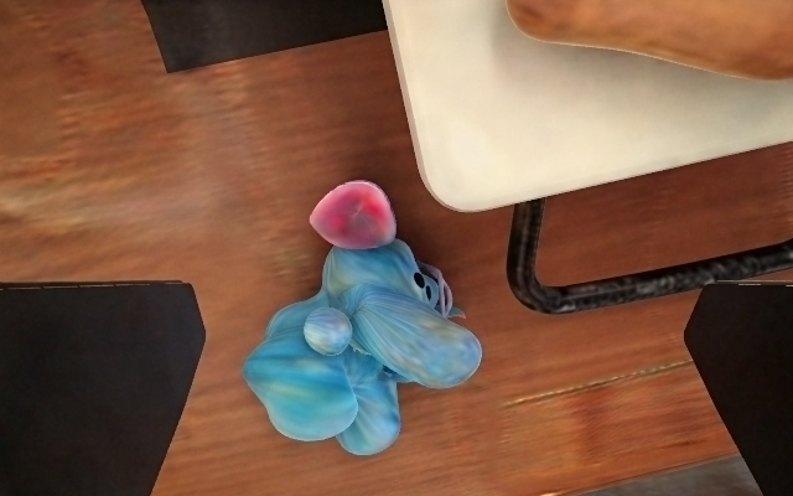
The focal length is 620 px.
**Question:** What is the depth gap between the gripper fingertips and the blue toy animal, along the approach direction only?
[a] 2.8cm [b] 5.7cm
**Answer:** b

**Question:** Which direction, left or right, aligns the end effector with the blue toy animal?
[a] left [b] right
**Answer:** a

**Question:** From fingertips to the spot at pixel 714,60, what's the distance?
[a] 5.3cm [b] 2.0cm [c] 3.2cm
**Answer:** a

**Question:** What direction, left or right, puts the gripper in line with the spot at pixel 193,143?
[a] left [b] right
**Answer:** a

**Question:** how far in front of the tool tip is the spot at pixel 301,226, along the approach
[a] 5.4cm [b] 10.1cm
**Answer:** b

